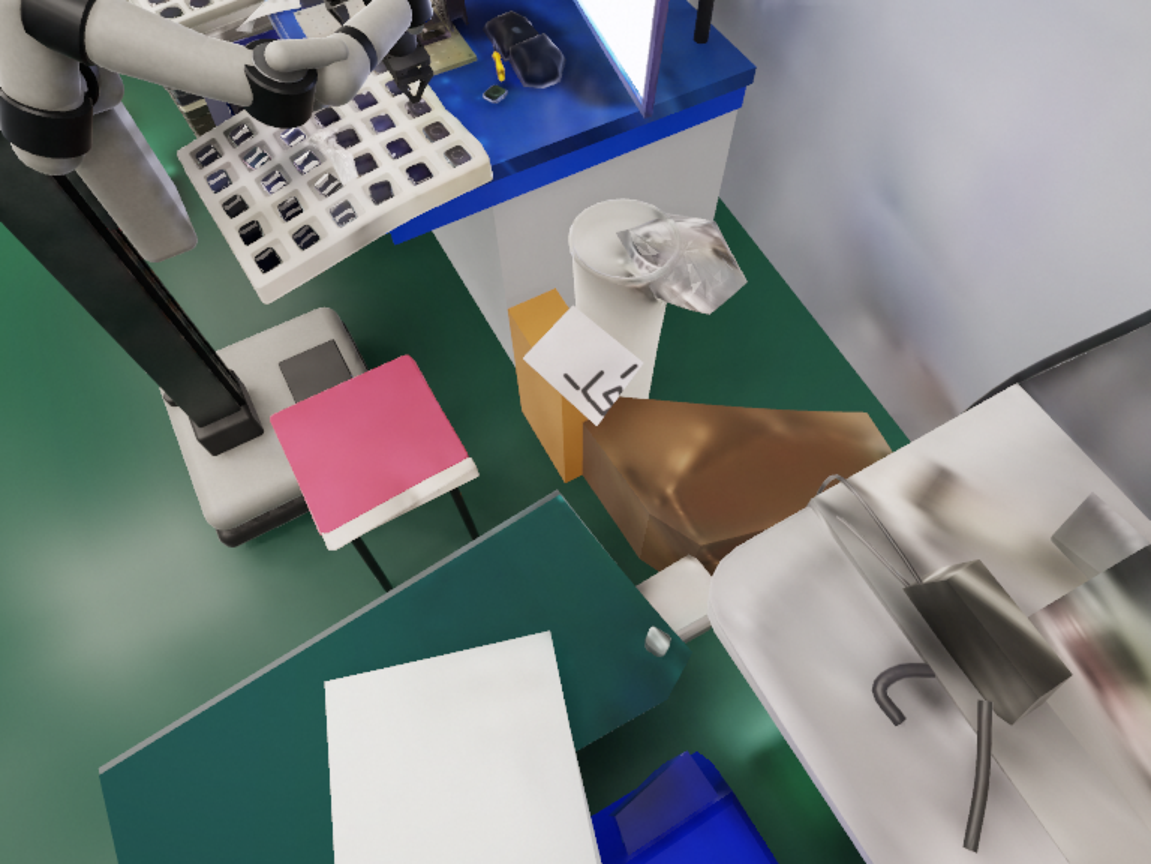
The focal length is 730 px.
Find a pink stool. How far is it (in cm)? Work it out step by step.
Location: (373, 471)
Edge pixels: (310, 512), (461, 443)
Span in the image = sqrt((461 - 310)^2 + (512 - 443)^2) = 166 px
Real span: about 31.1 cm
Distance = focal length * real span / span in the image = 730 * 31.1 / 166 = 136.8 cm
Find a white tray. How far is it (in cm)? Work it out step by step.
Location: (453, 179)
Edge pixels: (218, 227), (441, 103)
Span in the image = sqrt((441 - 218)^2 + (227 - 103)^2) = 255 px
Real span: about 46.5 cm
Distance = focal length * real span / span in the image = 730 * 46.5 / 255 = 133.1 cm
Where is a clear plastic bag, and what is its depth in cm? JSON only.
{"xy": [706, 269], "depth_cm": 145.9}
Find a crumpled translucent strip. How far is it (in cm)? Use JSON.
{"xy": [336, 153], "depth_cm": 131.4}
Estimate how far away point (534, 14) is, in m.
1.579
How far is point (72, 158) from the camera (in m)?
0.938
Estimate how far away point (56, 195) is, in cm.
109.3
